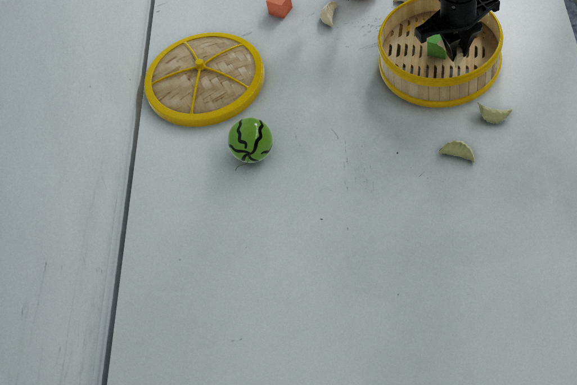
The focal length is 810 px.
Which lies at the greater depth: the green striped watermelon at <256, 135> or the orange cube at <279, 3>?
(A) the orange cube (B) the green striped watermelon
A
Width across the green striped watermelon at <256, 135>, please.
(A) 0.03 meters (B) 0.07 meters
B
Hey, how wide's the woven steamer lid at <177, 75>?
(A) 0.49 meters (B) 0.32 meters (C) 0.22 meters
C
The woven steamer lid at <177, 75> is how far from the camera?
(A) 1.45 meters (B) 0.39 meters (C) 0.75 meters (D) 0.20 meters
A
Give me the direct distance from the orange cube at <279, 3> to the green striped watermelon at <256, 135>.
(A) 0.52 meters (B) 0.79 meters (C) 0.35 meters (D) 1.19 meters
C
